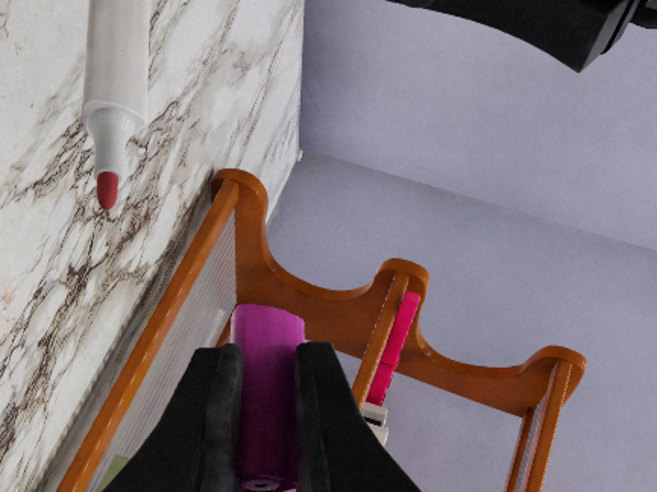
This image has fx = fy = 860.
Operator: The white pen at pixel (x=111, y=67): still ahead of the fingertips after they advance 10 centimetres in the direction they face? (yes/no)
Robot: No.
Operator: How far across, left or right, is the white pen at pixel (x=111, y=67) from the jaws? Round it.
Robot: Roughly 3 centimetres to the left.
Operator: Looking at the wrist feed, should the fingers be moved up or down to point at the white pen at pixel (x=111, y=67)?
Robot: Head up to aim at the white pen at pixel (x=111, y=67).
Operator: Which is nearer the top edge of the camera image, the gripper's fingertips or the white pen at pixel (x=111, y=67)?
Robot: The white pen at pixel (x=111, y=67) is nearer the top of the camera image than the gripper's fingertips.
